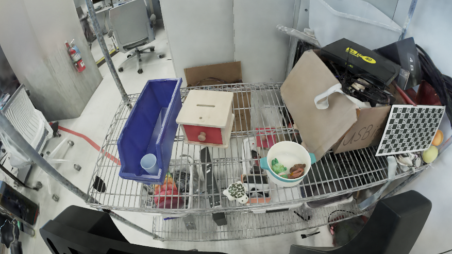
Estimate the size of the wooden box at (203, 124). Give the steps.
Physical size ~ 18.1 cm
Edge pixels: (201, 145), (208, 90)
Size in the image = sqrt((208 - 201)**2 + (145 - 90)**2) = 55 px
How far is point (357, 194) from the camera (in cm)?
89.3
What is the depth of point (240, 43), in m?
1.31
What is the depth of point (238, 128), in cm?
146.7
